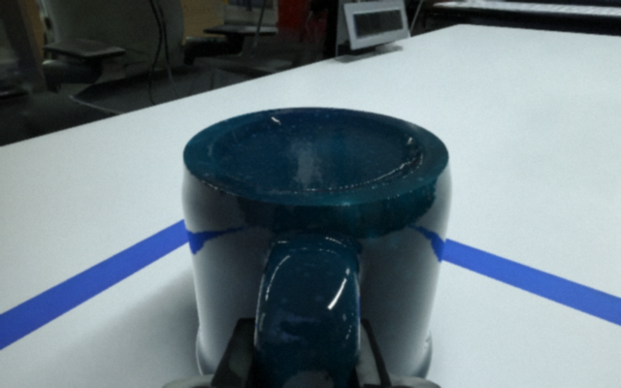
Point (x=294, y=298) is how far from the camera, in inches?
about 3.8 inches

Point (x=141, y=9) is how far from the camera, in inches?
about 54.3 inches

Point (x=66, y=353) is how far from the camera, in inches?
about 7.4 inches

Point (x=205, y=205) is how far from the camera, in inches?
about 5.0 inches

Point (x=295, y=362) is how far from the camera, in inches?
about 3.7 inches

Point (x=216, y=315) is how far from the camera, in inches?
about 5.9 inches

